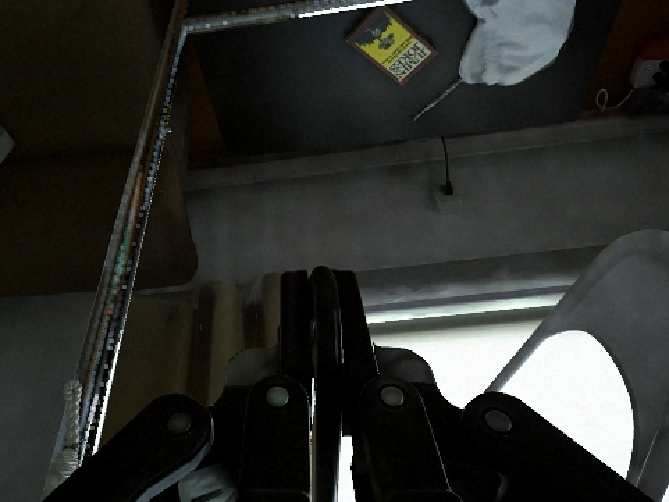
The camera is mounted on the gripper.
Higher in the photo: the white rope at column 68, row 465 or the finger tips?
The finger tips
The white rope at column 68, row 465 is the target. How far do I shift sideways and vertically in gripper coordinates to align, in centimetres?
12.4 cm left, 16.7 cm down
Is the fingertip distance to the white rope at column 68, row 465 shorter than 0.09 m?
No
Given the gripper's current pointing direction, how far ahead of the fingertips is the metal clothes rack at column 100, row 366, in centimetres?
About 12.7 cm
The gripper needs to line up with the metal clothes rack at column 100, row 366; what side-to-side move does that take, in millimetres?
128 mm left
